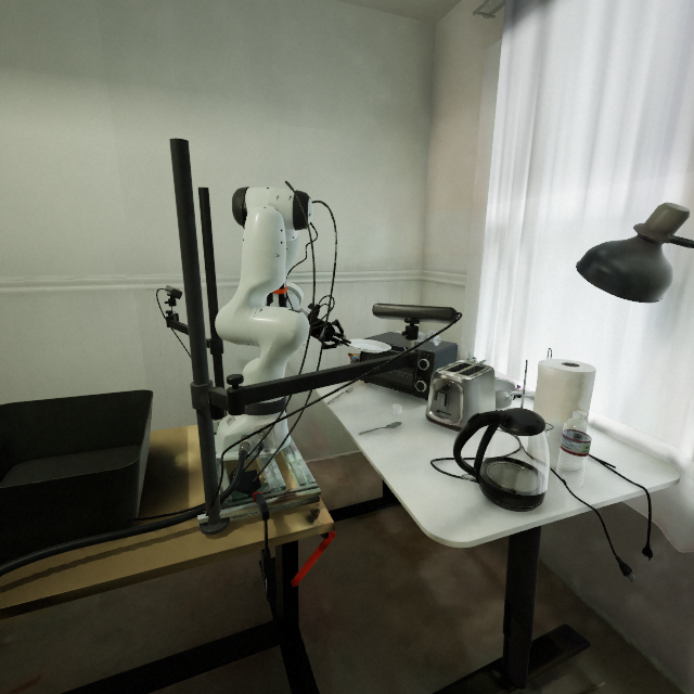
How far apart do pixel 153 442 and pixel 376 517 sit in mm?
1224

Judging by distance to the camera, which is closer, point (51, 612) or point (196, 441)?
point (196, 441)

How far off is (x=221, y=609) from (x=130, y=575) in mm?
941

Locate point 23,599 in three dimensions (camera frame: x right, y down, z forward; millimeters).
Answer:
(-556, 433, 654)

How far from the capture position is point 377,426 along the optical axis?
1.298 m

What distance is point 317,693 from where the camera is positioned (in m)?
1.092

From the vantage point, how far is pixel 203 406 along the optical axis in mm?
713

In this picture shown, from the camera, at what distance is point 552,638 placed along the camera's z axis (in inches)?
51.89

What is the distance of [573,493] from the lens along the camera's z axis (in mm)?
912

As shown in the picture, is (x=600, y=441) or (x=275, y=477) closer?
(x=275, y=477)

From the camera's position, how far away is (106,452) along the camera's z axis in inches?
43.42

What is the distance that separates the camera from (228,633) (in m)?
1.358

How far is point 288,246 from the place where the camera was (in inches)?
46.12

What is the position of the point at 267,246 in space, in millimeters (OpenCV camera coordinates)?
(-195, -245, 929)

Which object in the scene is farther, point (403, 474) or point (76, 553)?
point (403, 474)

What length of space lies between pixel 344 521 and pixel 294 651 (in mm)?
743

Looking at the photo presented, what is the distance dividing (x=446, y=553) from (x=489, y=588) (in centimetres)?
22.4
